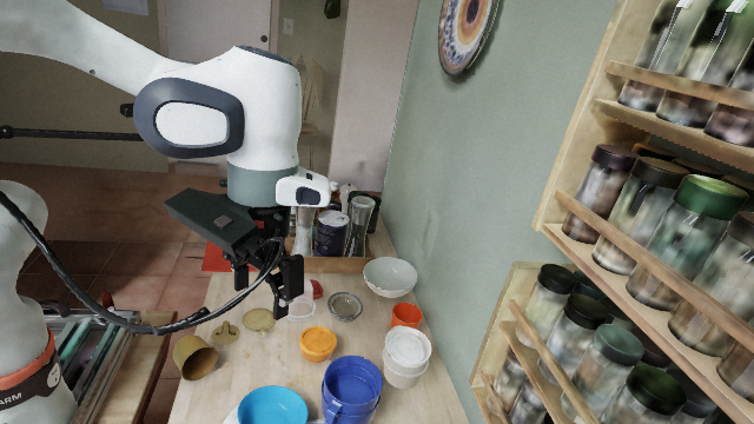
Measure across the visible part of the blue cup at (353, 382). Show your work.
True span ≈ 11.1 cm
Opposite edges: (353, 355), (353, 415)
Span in pixels = 415 - 355 = 60 px
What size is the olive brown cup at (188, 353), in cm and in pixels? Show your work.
True span ≈ 8.4 cm
Opposite edges: (177, 342), (209, 373)
Span in pixels = √((209 - 177)² + (373 - 342)²) = 45 px
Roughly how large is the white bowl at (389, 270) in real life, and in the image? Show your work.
True span ≈ 14.2 cm
Opposite edges: (364, 268), (414, 285)
Span in pixels = √((414 - 364)² + (285 - 268)²) = 53 px
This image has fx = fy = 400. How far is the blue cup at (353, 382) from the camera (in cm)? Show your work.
Depth = focal length · true span / span in pixels = 400 · 11.1 / 60 = 74.0 cm
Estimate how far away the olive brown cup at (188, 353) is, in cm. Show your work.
Depth = focal length · true span / span in pixels = 400 · 8.4 / 45 = 74.7 cm
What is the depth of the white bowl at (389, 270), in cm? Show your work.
Depth = focal length · true span / span in pixels = 400 · 14.2 / 53 = 107.2 cm
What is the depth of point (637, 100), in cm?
35.5
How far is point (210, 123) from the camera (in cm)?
42.9
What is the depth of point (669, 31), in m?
0.330
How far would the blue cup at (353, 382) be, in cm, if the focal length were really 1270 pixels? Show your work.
Depth = focal length · true span / span in pixels = 1270 · 11.1 / 60 = 234.9 cm
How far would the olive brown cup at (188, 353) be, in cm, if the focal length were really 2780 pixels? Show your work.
Depth = focal length · true span / span in pixels = 2780 · 8.4 / 45 = 518.9 cm
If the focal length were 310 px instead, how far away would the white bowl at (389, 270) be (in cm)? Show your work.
Depth = focal length · true span / span in pixels = 310 · 14.2 / 53 = 83.1 cm
